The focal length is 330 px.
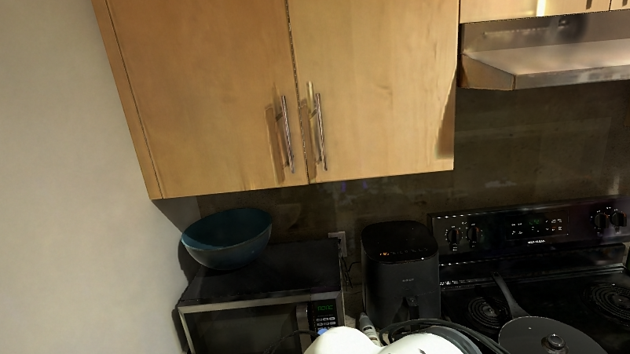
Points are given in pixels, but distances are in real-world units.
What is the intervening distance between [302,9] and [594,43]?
29.06 inches

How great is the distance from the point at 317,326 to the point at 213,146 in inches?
23.86

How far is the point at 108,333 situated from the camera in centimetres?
74.9

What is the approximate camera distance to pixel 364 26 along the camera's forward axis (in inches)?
31.69

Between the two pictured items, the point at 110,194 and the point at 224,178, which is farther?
the point at 224,178

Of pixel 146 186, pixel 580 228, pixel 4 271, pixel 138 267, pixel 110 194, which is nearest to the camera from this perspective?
pixel 4 271

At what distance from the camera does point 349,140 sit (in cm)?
89.9

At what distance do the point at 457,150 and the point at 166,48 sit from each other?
98.8 cm

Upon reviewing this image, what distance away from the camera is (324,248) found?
119.0cm

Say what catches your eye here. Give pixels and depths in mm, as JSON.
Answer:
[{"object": "dark bowl", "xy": [220, 234], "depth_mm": 1272}, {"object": "black air fryer", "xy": [410, 242], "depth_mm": 1123}, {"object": "black pan", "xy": [515, 308], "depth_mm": 993}, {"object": "cabinet door", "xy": [363, 61], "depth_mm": 831}]

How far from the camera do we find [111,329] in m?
0.76

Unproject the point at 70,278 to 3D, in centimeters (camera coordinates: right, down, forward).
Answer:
(-45.8, 19.2, 66.4)

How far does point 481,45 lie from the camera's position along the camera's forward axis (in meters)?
0.81

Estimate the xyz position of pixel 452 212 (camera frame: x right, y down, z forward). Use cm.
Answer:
(51.6, 13.2, 120.7)

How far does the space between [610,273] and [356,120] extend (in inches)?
47.04

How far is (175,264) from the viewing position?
1075 millimetres

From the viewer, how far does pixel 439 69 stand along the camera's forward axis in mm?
833

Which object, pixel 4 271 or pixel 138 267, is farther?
pixel 138 267
